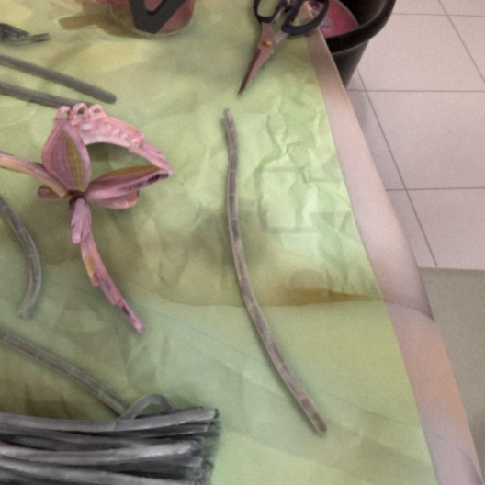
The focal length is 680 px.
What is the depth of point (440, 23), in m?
1.656
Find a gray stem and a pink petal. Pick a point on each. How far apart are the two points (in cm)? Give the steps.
Gray stem: pixel (31, 253), depth ≈ 48.4 cm
Pink petal: pixel (115, 130), depth ≈ 54.7 cm
Offset in the image plane ≈ 11.4 cm
Depth offset = 54.7 − 48.4 = 6.3 cm
Distance = √(offset in the image plane² + depth offset²) = √(11.4² + 6.3²) = 13.0 cm
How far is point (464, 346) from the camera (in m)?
0.849
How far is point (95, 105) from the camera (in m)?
0.549
